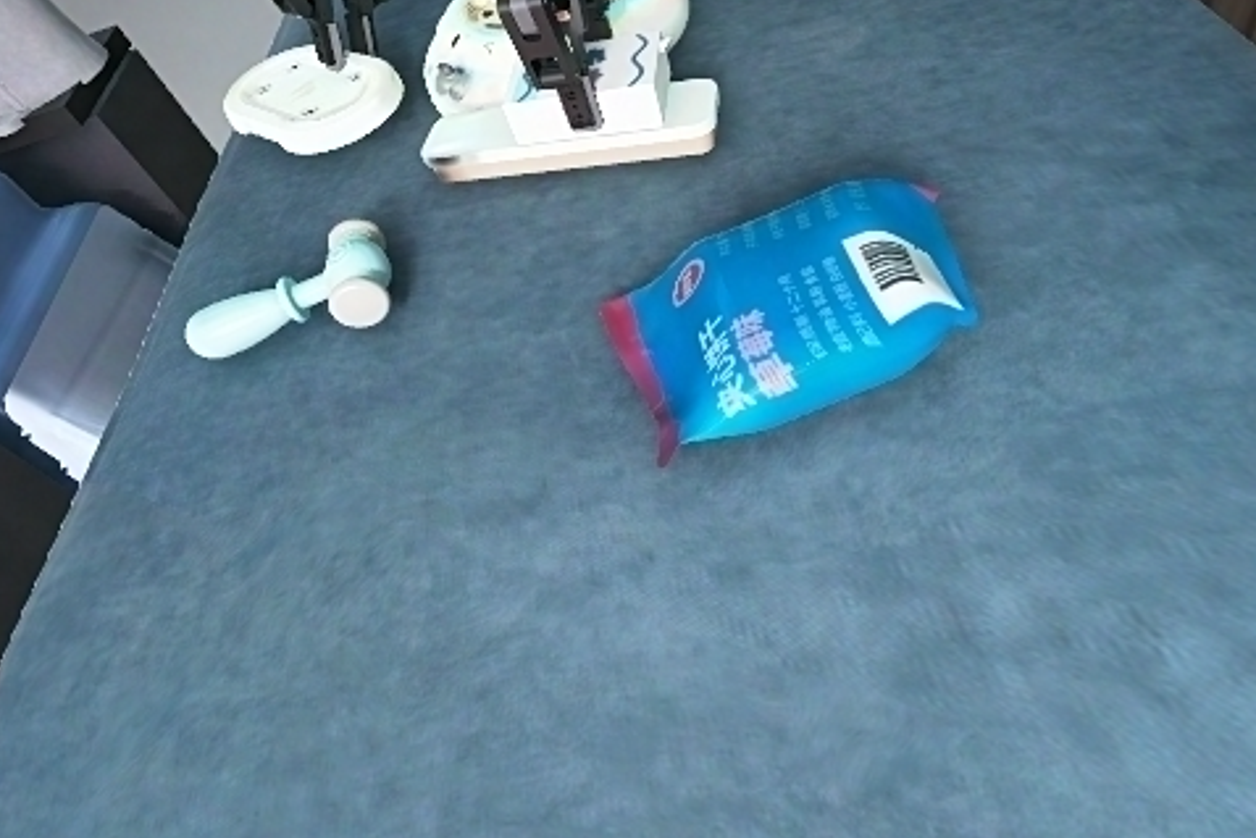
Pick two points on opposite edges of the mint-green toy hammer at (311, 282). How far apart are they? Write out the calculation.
Real span ≈ 11.0 cm
Edge pixels: (210, 304), (391, 265)
Span in pixels = √((391 − 210)² + (304 − 265)²) = 185 px
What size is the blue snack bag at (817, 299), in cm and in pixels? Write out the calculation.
Real span ≈ 15.8 cm
Edge pixels: (630, 375), (951, 246)
Span in pixels = √((951 − 630)² + (375 − 246)²) = 346 px
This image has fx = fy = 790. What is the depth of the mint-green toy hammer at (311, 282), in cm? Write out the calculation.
Depth = focal length × real span / span in pixels = 790 × 11.0 / 185 = 47.0 cm
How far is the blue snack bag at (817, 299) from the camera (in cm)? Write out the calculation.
Depth = focal length × real span / span in pixels = 790 × 15.8 / 346 = 36.1 cm
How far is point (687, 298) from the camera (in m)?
0.37
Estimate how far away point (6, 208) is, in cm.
70.4
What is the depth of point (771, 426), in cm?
34.8
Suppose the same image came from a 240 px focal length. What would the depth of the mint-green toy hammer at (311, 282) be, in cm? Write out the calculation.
Depth = focal length × real span / span in pixels = 240 × 11.0 / 185 = 14.3 cm
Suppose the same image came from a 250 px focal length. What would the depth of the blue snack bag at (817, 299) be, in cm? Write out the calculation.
Depth = focal length × real span / span in pixels = 250 × 15.8 / 346 = 11.4 cm
